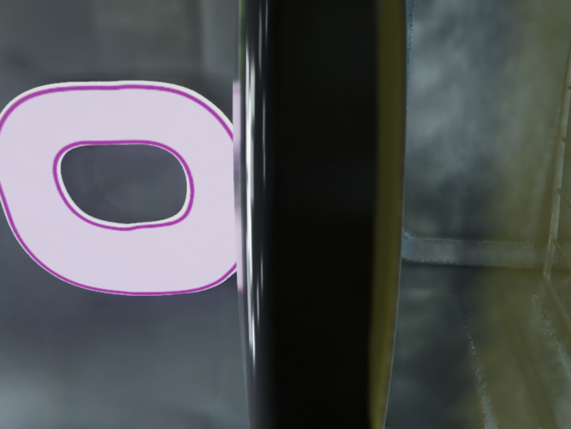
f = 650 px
For this image, determine the depth of the spot at pixel 381,133. Answer: ~6.8 centimeters
Camera distance of the spot at pixel 367,348? Answer: ~7.7 centimeters
Please give distance of the spot at pixel 349,359 from the spot at pixel 270,57. Answer: ~3.6 centimeters
Estimate depth: the spot at pixel 393,139. Answer: ~6.9 centimeters
